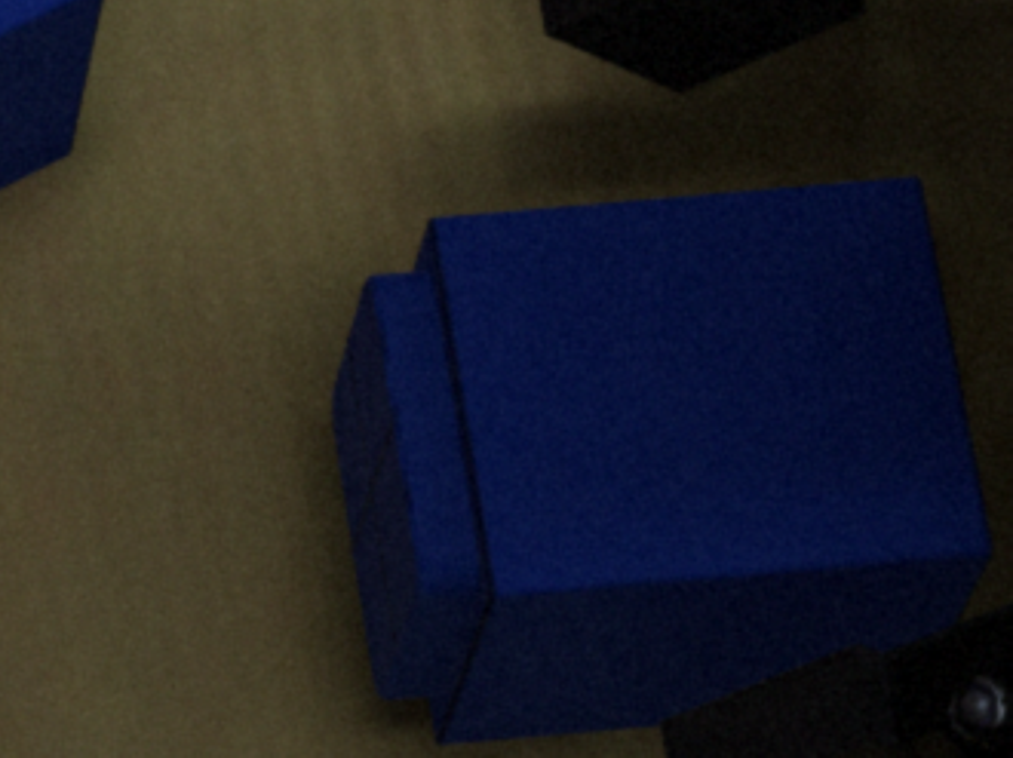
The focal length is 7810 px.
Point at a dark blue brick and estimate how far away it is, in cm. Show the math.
Position in the image: (633, 467)
Edge pixels: (344, 501), (966, 412)
Size in pixels = √((966 − 344)² + (501 − 412)²) = 628 px
True size ≈ 4.9 cm
Depth = focal length × true size / size in pixels = 7810 × 4.9 / 628 = 60.9 cm
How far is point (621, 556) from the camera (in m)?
0.58
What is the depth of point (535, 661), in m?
0.59
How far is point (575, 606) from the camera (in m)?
0.58
